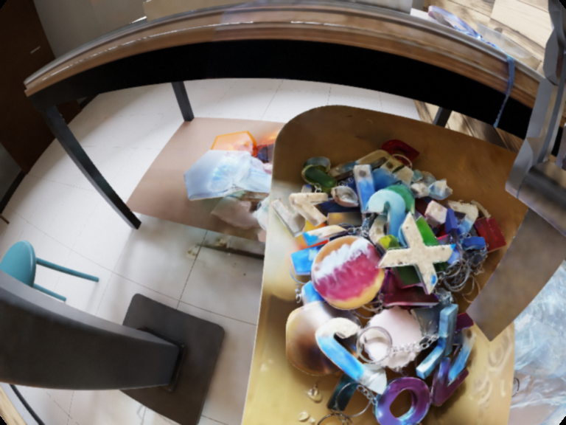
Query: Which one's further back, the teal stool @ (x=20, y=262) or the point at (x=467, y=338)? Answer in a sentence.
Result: My answer is the teal stool @ (x=20, y=262).
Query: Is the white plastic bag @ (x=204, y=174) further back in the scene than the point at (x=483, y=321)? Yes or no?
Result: yes
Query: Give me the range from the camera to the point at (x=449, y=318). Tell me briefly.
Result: About 0.126 m.
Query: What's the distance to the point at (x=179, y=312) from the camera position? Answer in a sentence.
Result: That's 0.786 m.
